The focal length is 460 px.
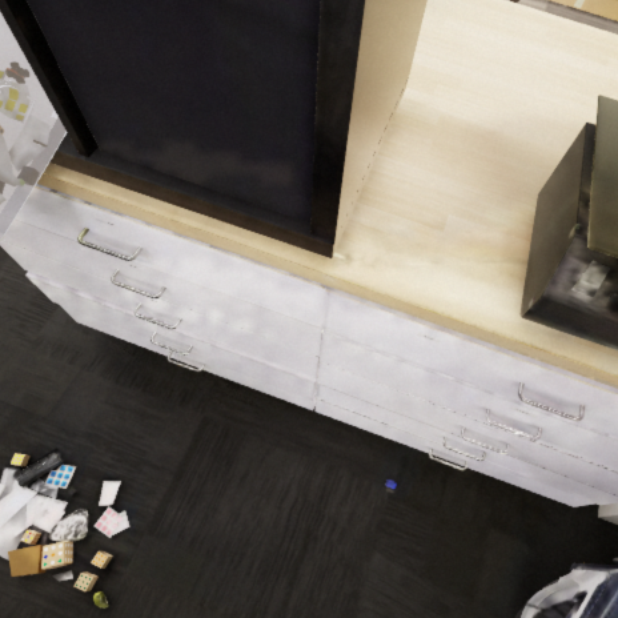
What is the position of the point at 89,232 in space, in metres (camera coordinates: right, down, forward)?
(-0.374, -0.132, 0.836)

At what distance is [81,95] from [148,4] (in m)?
0.20

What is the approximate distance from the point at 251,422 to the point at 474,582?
776 millimetres

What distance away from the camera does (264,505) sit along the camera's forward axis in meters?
1.29

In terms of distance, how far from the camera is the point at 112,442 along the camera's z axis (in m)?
1.37

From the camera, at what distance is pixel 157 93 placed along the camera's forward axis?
21.62 inches

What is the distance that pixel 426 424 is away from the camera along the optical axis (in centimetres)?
101.8

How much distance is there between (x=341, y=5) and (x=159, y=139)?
33.5 cm

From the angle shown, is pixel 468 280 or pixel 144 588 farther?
pixel 144 588

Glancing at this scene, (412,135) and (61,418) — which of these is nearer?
(412,135)

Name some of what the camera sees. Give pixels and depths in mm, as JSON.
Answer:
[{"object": "counter drawer", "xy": [152, 251], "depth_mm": 806}]

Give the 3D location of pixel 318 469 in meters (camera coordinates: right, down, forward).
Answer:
(0.035, 0.475, 1.339)

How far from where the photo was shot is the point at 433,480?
4.344 ft

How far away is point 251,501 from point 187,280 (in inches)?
29.34

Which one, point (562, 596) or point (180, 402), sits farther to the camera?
point (180, 402)

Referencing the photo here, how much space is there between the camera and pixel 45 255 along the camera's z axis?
103.2 cm

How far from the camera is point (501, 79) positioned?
0.88 m

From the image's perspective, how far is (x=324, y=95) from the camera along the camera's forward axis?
436 mm
